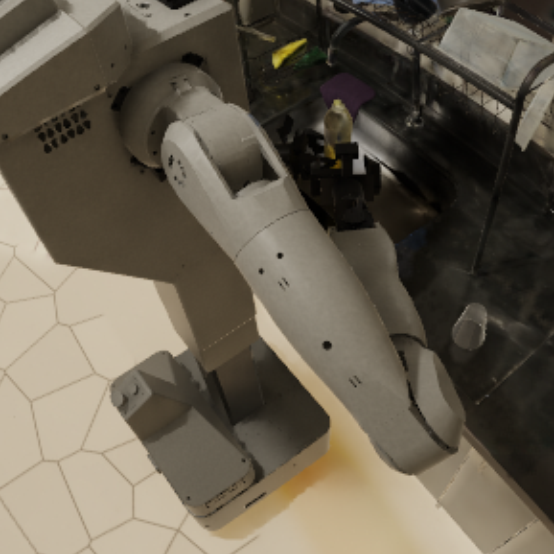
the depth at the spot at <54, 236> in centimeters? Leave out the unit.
88.4
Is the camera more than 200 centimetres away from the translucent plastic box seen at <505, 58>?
Nope.
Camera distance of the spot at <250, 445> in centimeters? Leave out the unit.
179.1
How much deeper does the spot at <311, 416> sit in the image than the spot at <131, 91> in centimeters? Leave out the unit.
102.7
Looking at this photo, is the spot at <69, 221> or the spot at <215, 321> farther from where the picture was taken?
spot at <215, 321>
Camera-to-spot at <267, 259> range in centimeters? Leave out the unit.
71.7
